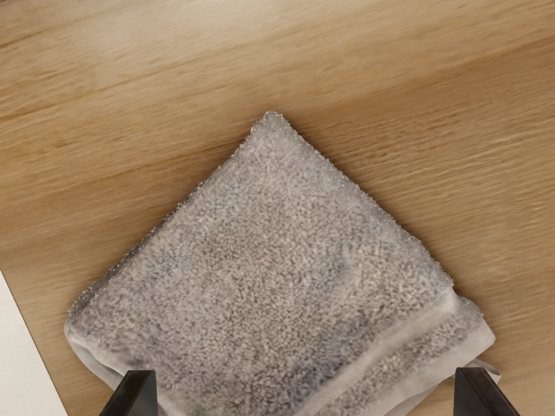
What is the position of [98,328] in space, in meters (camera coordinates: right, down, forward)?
(-0.096, 0.065, 0.265)

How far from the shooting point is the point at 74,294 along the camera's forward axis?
30.1 centimetres

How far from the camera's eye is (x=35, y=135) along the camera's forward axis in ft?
0.918

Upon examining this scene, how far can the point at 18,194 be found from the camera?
28.9cm

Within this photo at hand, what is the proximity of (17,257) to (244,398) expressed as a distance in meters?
0.160

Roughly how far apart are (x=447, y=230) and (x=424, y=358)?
0.072m

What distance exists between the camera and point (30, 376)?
1.145 m

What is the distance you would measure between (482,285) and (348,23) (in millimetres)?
166

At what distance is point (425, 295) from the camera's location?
25.9 centimetres

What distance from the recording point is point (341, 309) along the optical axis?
26.6 cm

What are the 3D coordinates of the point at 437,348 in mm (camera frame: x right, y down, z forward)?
(87, 76, 263)

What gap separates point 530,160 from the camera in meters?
0.261

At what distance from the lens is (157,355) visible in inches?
11.12

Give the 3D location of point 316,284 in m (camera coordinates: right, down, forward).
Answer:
(0.021, 0.041, 0.262)

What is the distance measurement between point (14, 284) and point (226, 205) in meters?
0.150

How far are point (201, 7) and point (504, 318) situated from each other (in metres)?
0.244

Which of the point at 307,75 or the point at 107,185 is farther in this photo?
the point at 107,185

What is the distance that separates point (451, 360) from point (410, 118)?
13.3 centimetres

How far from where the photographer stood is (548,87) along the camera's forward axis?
0.252m
